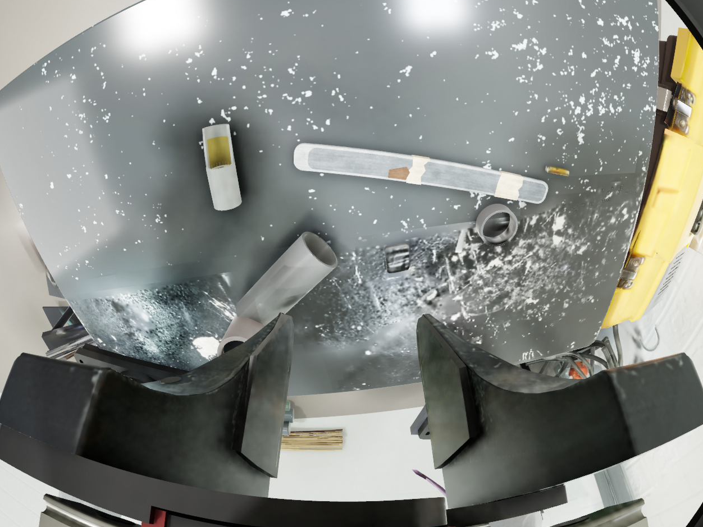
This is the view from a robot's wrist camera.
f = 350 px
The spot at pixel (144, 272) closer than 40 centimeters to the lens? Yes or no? yes
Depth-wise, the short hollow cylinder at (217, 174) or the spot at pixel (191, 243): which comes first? short hollow cylinder at (217, 174)
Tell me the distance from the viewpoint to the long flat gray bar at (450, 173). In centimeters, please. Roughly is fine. 24
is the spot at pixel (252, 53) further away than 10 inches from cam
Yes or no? no
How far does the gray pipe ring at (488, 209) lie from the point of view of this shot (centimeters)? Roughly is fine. 26
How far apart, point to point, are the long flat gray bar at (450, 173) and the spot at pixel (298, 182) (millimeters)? 110
